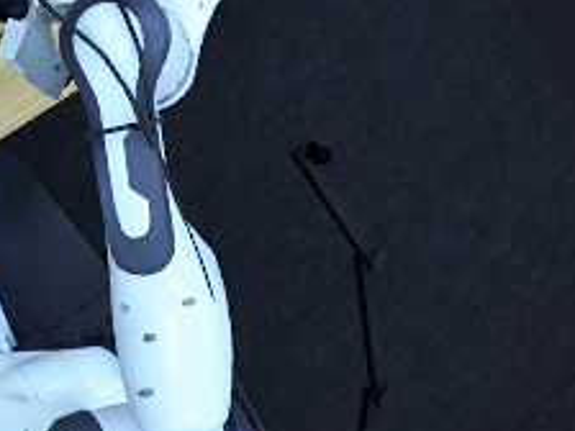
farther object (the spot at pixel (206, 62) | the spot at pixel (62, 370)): the spot at pixel (206, 62)
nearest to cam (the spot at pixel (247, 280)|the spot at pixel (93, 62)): the spot at pixel (93, 62)
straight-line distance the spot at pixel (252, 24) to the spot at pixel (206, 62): 0.13 m
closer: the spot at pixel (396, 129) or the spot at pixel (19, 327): the spot at pixel (19, 327)
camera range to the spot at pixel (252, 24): 3.11 m
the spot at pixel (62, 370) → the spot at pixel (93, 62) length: 0.53 m
